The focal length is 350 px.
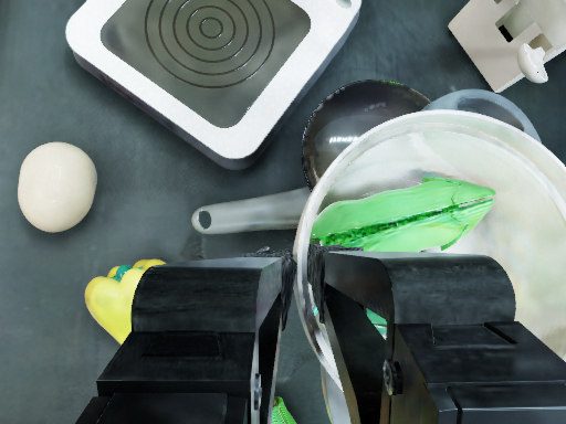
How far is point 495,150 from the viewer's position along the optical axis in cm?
14.1

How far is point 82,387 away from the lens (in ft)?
0.774

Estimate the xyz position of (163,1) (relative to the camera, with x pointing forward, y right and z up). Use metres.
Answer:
(0.246, -0.084, 0.148)

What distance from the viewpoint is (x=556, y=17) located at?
0.717ft

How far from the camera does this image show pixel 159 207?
0.258 metres

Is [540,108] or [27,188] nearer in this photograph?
[27,188]

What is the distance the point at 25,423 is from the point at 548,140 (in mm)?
454

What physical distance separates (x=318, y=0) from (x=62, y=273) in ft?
0.887

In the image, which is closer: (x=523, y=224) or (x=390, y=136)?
(x=390, y=136)

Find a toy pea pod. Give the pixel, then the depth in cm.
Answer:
(338, 214), 15.2 cm

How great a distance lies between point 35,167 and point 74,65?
0.101 meters

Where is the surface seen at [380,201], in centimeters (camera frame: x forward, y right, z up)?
(15.7, 4.4, 0.5)

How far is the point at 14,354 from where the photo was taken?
234 mm

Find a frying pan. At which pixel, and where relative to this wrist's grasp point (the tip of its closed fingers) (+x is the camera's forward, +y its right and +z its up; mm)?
(227, 215), offset (91, -42, 15)

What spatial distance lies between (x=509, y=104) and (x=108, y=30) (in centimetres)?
24.5

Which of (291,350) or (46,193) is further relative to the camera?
(291,350)

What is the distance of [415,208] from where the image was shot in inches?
6.10

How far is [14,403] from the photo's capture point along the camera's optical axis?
0.754 feet

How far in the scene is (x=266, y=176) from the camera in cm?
27.1
